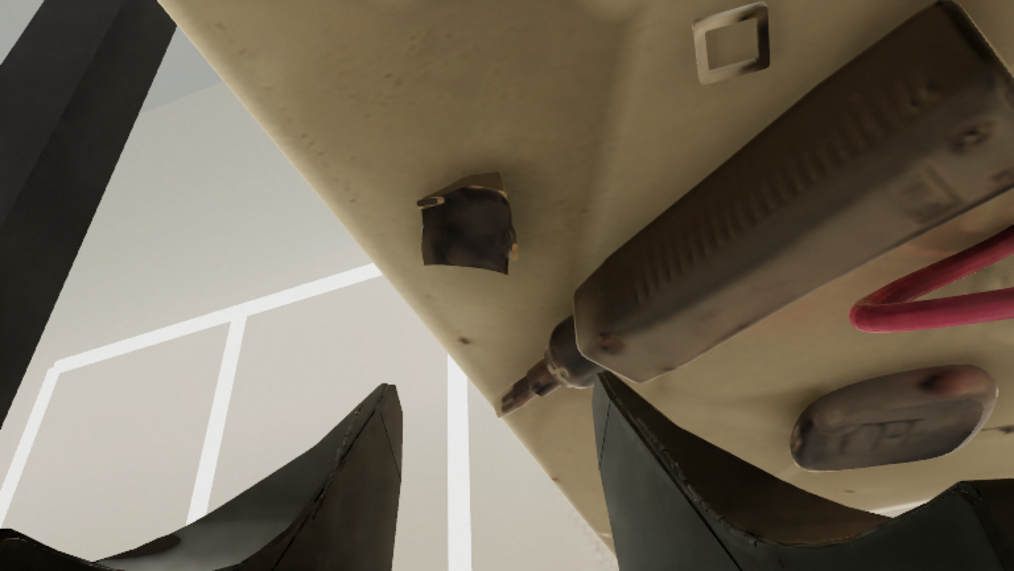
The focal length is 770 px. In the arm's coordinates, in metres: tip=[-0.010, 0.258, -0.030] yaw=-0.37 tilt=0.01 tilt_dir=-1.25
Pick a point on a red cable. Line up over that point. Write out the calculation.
Red cable: pixel (886, 308)
Spot straight below the gripper: (487, 224)
Error right in the picture ≈ 0.082 m
Error up in the picture ≈ -0.006 m
Picture right, in the arm's axes = (cos(yaw), sin(yaw)) = (cos(-0.37), sin(-0.37)) = (0.932, -0.362)
Picture up, in the arm's axes = (-sin(yaw), cos(yaw)) = (0.362, 0.932)
Move = error right × picture right + error up × picture up = 0.082 × (0.932, -0.362) + (-0.006) × (0.362, 0.932) = (0.074, -0.035) m
Target = tip + move = (-0.010, 0.258) + (0.074, -0.035) = (0.064, 0.223) m
Distance to move = √(0.074² + (-0.035)²) = 0.082 m
Already lined up (within 0.02 m)? 0.082 ≥ 0.02, so no
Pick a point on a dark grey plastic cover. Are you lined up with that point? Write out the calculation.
Dark grey plastic cover: pixel (923, 411)
Spot straight below the gripper: (487, 224)
Error right in the picture ≈ 0.125 m
Error up in the picture ≈ -0.079 m
Picture right, in the arm's axes = (cos(yaw), sin(yaw)) = (cos(-0.37), sin(-0.37)) = (0.932, -0.362)
Picture up, in the arm's axes = (-sin(yaw), cos(yaw)) = (0.362, 0.932)
Move = error right × picture right + error up × picture up = 0.125 × (0.932, -0.362) + (-0.079) × (0.362, 0.932) = (0.088, -0.119) m
Target = tip + move = (-0.010, 0.258) + (0.088, -0.119) = (0.078, 0.139) m
Distance to move = √(0.088² + (-0.119)²) = 0.148 m
Lined up (within 0.02 m)? 0.148 ≥ 0.02, so no
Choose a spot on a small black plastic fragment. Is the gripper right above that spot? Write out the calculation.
Small black plastic fragment: pixel (468, 230)
Spot straight below the gripper: (487, 224)
Error right in the picture ≈ -0.004 m
Error up in the picture ≈ -0.003 m
Picture right, in the arm's axes = (cos(yaw), sin(yaw)) = (cos(-0.37), sin(-0.37)) = (0.932, -0.362)
Picture up, in the arm's axes = (-sin(yaw), cos(yaw)) = (0.362, 0.932)
Move = error right × picture right + error up × picture up = -0.004 × (0.932, -0.362) + (-0.003) × (0.362, 0.932) = (-0.005, -0.001) m
Target = tip + move = (-0.010, 0.258) + (-0.005, -0.001) = (-0.015, 0.257) m
Distance to move = √((-0.005)² + (-0.001)²) = 0.005 m
Lined up (within 0.02 m)? 0.005 < 0.02, so yes
